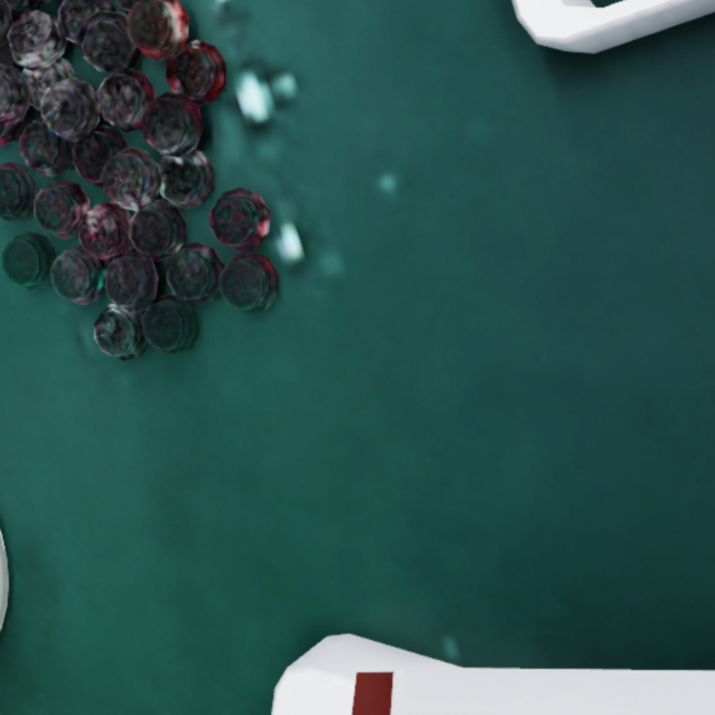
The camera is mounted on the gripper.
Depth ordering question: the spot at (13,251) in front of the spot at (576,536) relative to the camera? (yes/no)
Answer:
No.
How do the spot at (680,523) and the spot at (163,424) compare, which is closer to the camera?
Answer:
The spot at (680,523).
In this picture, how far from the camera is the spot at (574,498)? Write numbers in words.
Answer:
Nineteen centimetres.
